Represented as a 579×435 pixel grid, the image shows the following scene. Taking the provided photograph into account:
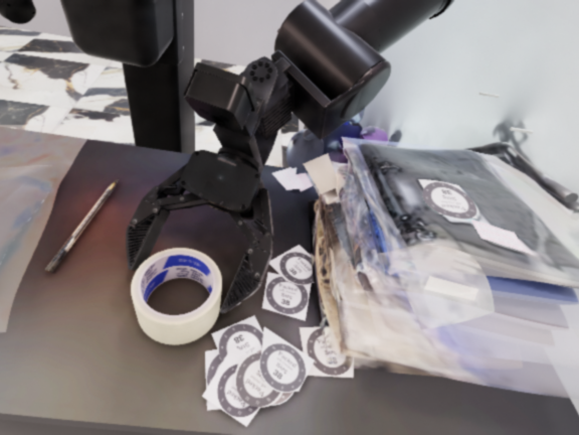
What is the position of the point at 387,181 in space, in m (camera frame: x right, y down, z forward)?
(0.111, -0.041, 0.392)

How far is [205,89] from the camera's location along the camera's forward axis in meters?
0.247

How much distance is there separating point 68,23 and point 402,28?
61.1cm

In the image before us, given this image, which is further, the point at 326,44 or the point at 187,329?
the point at 326,44

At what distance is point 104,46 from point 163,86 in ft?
0.765

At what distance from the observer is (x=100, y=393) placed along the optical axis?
29.4 centimetres

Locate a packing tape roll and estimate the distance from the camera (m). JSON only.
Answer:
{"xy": [149, 269], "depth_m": 0.343}

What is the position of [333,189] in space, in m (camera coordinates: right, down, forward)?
(0.060, -0.038, 0.472)

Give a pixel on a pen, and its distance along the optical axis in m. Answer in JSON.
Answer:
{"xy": [58, 257], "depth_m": 0.369}

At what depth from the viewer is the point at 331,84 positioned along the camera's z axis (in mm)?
364

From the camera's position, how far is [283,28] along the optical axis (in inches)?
14.69

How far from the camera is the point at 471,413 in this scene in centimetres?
36.0

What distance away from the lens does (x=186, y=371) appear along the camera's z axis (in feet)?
1.064

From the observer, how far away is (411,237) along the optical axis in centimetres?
32.5

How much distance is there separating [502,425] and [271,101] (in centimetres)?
40.7

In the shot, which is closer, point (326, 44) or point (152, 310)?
point (152, 310)

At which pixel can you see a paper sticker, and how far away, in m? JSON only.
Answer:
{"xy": [223, 382], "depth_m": 0.320}

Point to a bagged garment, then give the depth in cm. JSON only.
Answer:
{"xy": [459, 234], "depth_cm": 33.0}

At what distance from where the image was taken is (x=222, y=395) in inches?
12.29

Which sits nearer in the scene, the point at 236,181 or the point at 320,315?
the point at 236,181

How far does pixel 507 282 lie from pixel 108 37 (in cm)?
74.8
